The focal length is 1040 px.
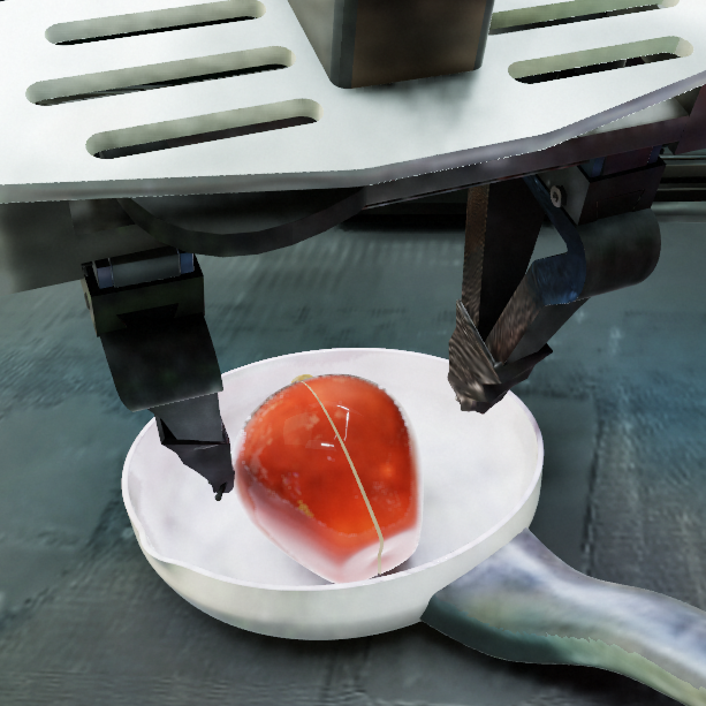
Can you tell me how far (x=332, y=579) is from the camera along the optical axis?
271mm

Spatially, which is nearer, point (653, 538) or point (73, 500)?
point (653, 538)

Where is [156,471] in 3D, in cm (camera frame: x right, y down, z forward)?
(-5.8, 3.5, 30.9)

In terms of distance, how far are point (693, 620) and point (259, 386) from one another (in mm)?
168

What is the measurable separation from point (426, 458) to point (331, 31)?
18.3cm

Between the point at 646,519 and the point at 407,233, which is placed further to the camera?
the point at 407,233

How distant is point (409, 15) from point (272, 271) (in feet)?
1.041

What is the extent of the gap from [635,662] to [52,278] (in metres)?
0.138

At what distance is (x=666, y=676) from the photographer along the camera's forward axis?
206 mm

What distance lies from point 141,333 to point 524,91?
0.080 metres

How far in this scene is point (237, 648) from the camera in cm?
26.7

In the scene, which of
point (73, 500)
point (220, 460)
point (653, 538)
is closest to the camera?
point (220, 460)

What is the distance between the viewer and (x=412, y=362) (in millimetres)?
336

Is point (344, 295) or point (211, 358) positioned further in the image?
point (344, 295)

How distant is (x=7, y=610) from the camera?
0.288 m

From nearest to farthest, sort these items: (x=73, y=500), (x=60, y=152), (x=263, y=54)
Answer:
(x=60, y=152) < (x=263, y=54) < (x=73, y=500)

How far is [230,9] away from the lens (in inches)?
7.58

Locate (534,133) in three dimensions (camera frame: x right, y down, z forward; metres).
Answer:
(0.030, -0.037, 0.174)

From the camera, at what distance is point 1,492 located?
0.340m

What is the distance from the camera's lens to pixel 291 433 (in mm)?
264

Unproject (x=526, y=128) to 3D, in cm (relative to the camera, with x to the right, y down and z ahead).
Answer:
(2.9, -3.8, 17.5)

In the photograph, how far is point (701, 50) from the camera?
194 mm

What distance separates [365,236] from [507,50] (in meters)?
0.324
